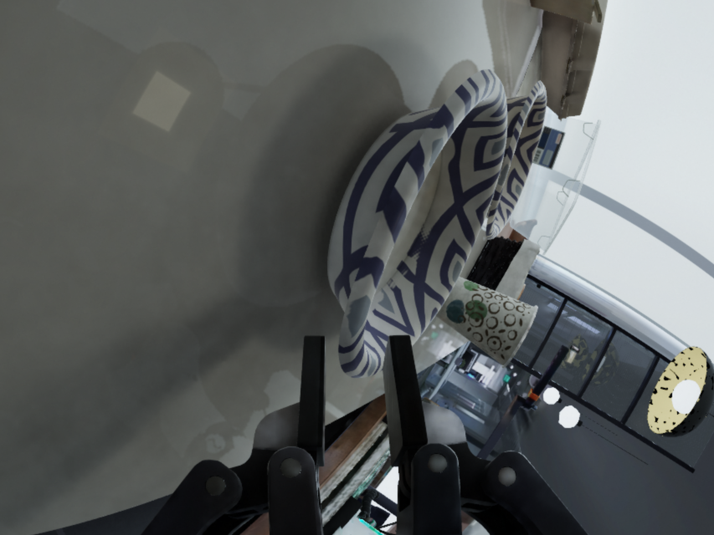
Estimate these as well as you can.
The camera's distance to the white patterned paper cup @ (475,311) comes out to 38.3 centimeters.
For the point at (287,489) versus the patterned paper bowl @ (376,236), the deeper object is the patterned paper bowl @ (376,236).
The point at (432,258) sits 21.0 centimeters from the camera.
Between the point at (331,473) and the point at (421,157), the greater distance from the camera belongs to the point at (331,473).
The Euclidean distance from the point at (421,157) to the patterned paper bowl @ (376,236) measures 2.5 centimeters.
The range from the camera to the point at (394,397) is 9.3 centimeters.
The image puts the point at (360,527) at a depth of 39.9 centimeters.
